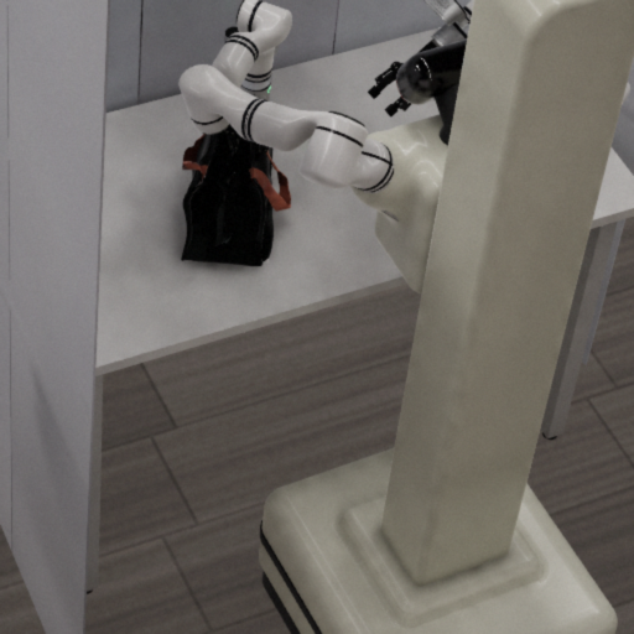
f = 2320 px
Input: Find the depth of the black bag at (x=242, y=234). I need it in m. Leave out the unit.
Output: 4.15
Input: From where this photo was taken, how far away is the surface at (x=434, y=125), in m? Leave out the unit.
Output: 3.78
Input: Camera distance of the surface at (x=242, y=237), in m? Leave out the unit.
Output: 4.16
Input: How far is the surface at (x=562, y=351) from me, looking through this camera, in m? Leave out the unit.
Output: 4.76
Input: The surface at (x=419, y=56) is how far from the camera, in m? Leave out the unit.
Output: 3.71
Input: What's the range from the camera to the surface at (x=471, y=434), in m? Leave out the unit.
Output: 3.94
